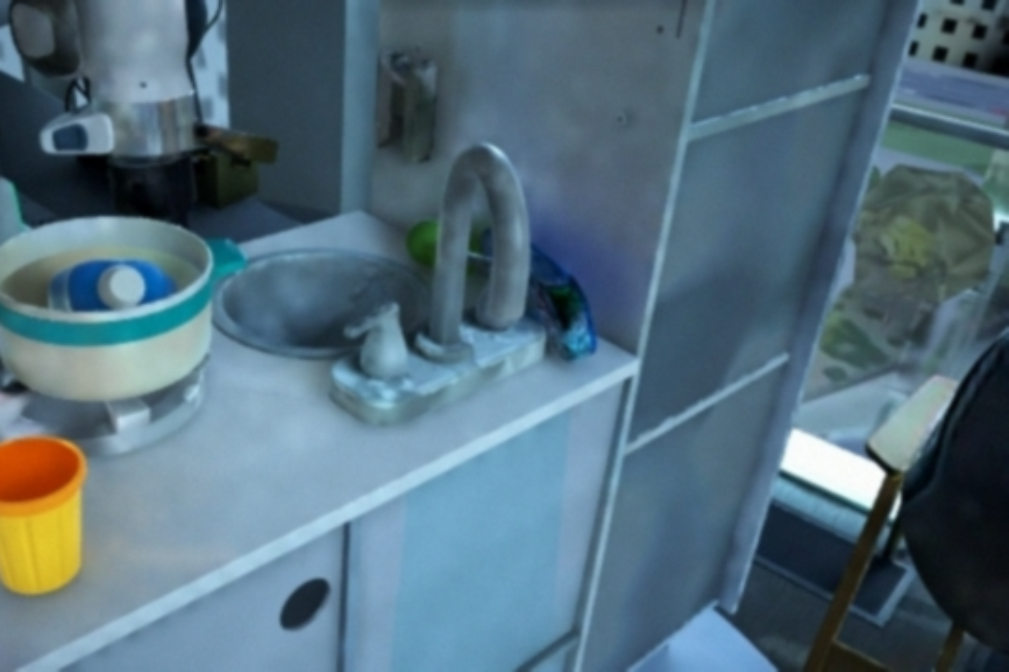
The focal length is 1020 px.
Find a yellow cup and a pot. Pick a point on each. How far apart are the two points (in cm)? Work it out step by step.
Yellow cup: at (27, 532), depth ≈ 44.6 cm
Pot: at (90, 363), depth ≈ 53.6 cm
Offset across the image ≈ 7.2 cm
Depth offset = 53.6 - 44.6 = 9.0 cm
Total distance = √(offset across the image² + depth offset²) = √(7.2² + 9.0²) = 11.5 cm
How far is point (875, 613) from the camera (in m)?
2.162
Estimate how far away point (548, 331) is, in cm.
67.9
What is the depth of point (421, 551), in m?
0.623
